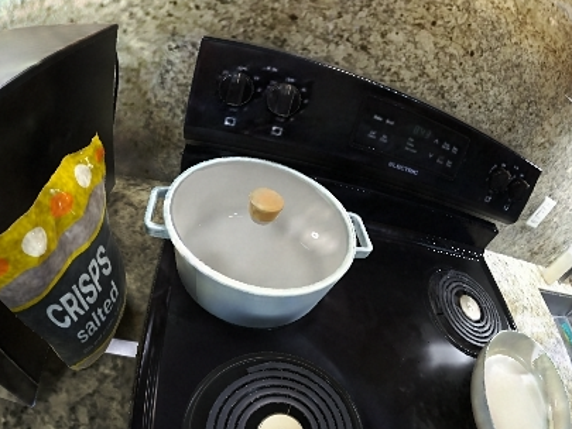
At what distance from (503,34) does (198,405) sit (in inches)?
31.76

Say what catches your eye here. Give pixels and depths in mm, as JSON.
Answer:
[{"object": "cookware", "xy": [308, 232], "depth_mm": 398}, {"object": "snack bag", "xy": [40, 260], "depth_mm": 201}, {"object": "pan", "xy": [523, 370], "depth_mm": 463}, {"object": "white pot", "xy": [197, 285], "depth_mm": 357}]

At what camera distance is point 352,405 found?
1.172ft

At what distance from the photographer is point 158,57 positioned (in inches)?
19.61

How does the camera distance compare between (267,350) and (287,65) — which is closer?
(267,350)

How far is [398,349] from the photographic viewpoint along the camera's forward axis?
451 millimetres

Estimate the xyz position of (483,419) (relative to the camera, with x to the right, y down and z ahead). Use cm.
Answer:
(29.1, 28.5, 33.0)

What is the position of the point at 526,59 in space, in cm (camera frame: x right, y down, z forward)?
(50.1, -35.2, 49.5)

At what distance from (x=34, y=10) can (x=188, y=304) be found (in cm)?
61.4

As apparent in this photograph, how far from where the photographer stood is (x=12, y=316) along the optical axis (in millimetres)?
242

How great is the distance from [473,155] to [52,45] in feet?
2.303

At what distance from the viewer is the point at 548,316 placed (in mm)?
760

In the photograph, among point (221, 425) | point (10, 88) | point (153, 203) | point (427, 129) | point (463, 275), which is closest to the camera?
point (10, 88)

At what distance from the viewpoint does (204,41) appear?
1.350 feet

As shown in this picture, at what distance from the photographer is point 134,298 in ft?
1.482

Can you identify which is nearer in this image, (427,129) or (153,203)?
(153,203)

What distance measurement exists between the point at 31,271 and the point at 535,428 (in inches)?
30.40

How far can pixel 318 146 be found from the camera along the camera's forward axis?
50.9cm
